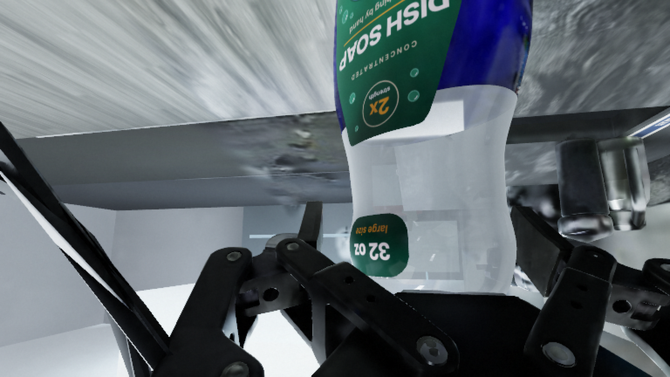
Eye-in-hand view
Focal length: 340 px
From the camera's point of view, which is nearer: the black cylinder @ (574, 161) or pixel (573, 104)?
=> pixel (573, 104)
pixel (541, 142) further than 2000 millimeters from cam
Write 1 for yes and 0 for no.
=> 0
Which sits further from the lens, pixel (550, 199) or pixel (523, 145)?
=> pixel (550, 199)
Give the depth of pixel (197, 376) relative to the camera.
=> 69 millimeters
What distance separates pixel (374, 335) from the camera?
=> 78 millimeters
